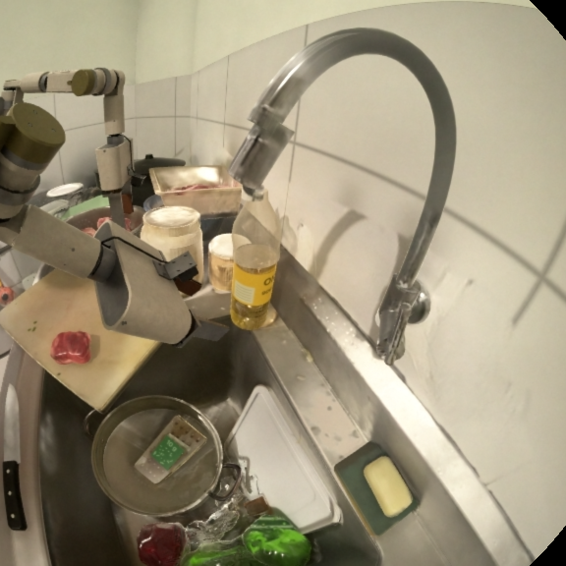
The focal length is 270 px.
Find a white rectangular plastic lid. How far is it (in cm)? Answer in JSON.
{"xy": [270, 454], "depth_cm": 40.1}
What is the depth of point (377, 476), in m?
0.24
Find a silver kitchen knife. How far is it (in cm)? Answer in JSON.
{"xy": [9, 469], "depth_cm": 19.3}
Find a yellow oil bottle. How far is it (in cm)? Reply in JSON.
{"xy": [250, 301], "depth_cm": 42.1}
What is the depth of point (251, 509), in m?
0.39
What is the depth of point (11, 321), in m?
0.39
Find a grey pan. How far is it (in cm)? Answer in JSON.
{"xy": [126, 488], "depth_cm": 36.6}
